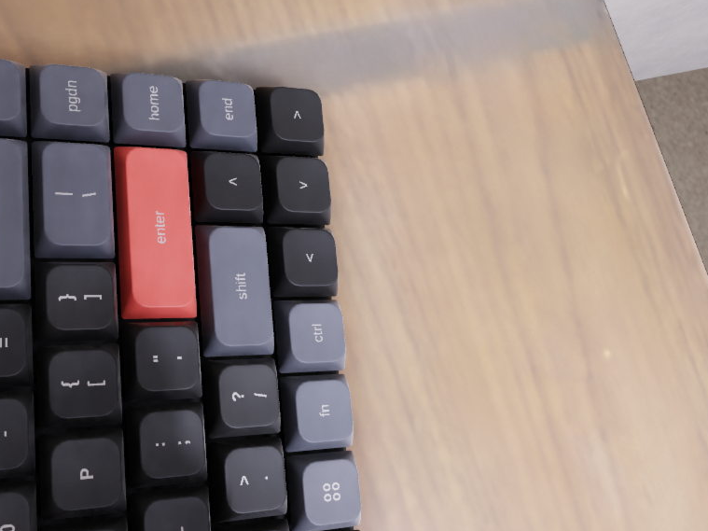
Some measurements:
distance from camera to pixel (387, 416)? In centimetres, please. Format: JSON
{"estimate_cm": 23.1}
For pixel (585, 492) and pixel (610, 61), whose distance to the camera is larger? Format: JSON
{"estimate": "pixel (610, 61)"}
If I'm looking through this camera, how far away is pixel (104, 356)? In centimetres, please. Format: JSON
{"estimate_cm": 18.0}
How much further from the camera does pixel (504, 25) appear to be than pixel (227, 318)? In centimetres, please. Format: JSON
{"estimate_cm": 8.5}
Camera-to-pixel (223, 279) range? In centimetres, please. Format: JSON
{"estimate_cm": 19.8}
